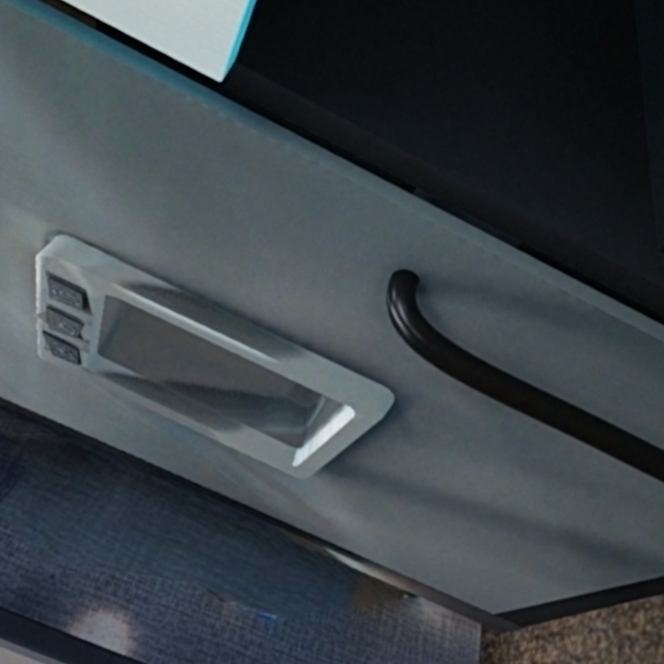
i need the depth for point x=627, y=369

around 27.4 cm

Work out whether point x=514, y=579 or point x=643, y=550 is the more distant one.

point x=514, y=579

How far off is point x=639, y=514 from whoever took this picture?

around 35.6 cm

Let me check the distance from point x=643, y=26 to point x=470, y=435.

around 23.4 cm

